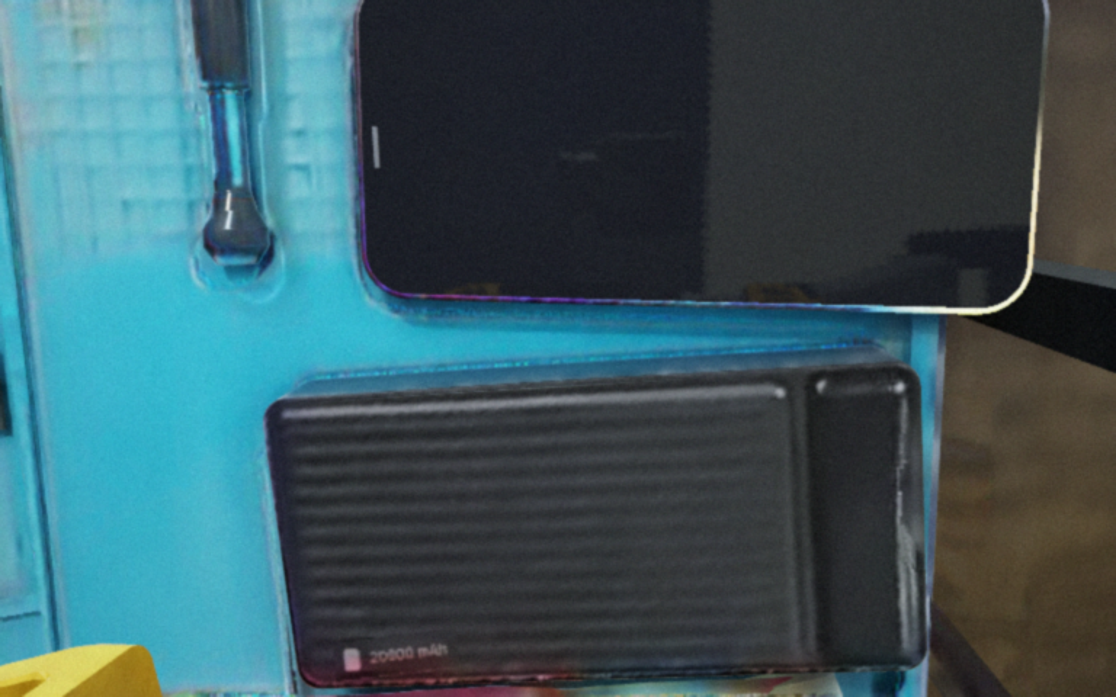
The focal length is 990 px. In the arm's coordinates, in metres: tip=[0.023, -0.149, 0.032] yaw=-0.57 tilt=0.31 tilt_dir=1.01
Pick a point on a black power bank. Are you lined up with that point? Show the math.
Black power bank: pixel (619, 474)
Spot straight below the gripper: (622, 430)
Error right in the image ≈ 0.000 m
Error up in the image ≈ -0.009 m
Image right, in the arm's axes = (cos(yaw), sin(yaw)) = (cos(-0.57), sin(-0.57)) = (0.842, -0.540)
Image up, in the arm's axes = (-sin(yaw), cos(yaw)) = (0.540, 0.842)
Move = error right × image right + error up × image up = 0.000 × (0.842, -0.540) + (-0.009) × (0.540, 0.842) = (-0.005, -0.008) m
Goal = tip + move = (0.023, -0.149) + (-0.005, -0.008) = (0.018, -0.157) m
Distance to move = √((-0.005)² + (-0.008)²) = 0.009 m
Lined up (within 0.02 m)? 0.009 < 0.02, so yes
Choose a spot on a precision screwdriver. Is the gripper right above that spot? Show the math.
Precision screwdriver: pixel (227, 21)
Spot straight below the gripper: (622, 430)
Error right in the image ≈ -0.083 m
Error up in the image ≈ 0.082 m
Image right, in the arm's axes = (cos(yaw), sin(yaw)) = (cos(-0.57), sin(-0.57)) = (0.842, -0.540)
Image up, in the arm's axes = (-sin(yaw), cos(yaw)) = (0.540, 0.842)
Move = error right × image right + error up × image up = -0.083 × (0.842, -0.540) + 0.082 × (0.540, 0.842) = (-0.026, 0.114) m
Goal = tip + move = (0.023, -0.149) + (-0.026, 0.114) = (-0.003, -0.035) m
Distance to move = √((-0.026)² + 0.114²) = 0.117 m
Lined up (within 0.02 m)? 0.117 ≥ 0.02, so no
